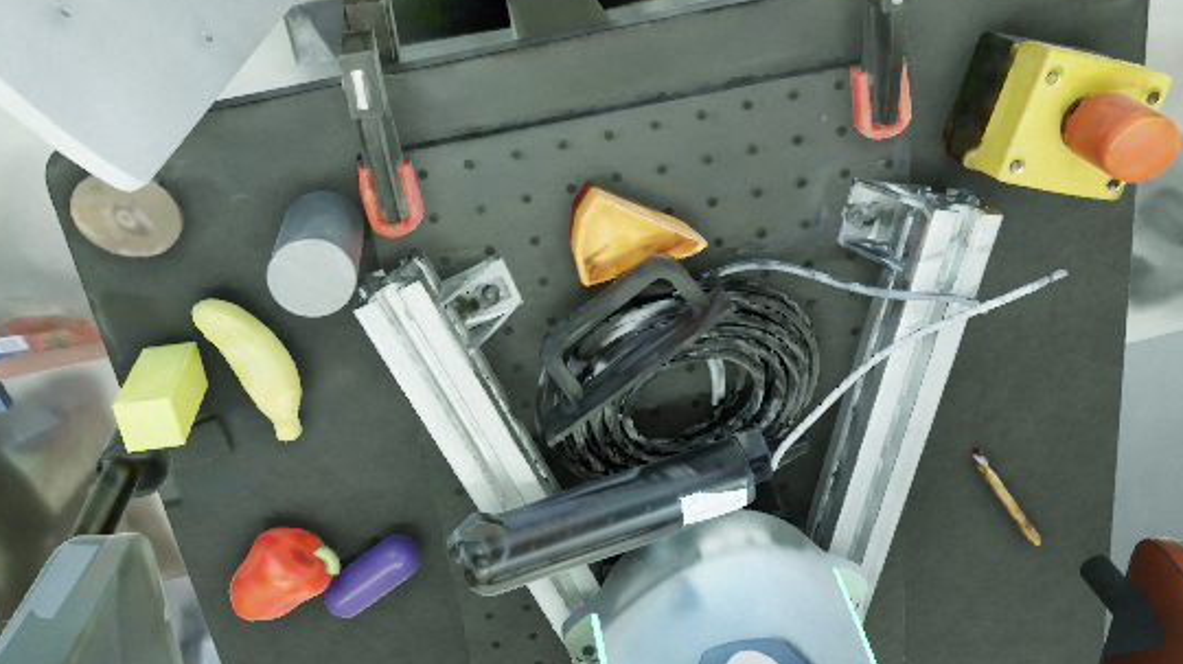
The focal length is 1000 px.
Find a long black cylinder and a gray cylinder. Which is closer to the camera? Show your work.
Long black cylinder: at (515, 555), depth: about 53.5 cm
Gray cylinder: at (309, 248), depth: about 48.6 cm
Compare the depths: 48.6 < 53.5
Answer: gray cylinder
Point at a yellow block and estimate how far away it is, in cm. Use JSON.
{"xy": [141, 415], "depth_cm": 51.8}
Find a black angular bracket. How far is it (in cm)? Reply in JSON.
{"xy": [664, 347], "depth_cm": 52.7}
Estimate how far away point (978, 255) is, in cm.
53.9
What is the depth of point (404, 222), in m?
0.529
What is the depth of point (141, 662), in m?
0.082
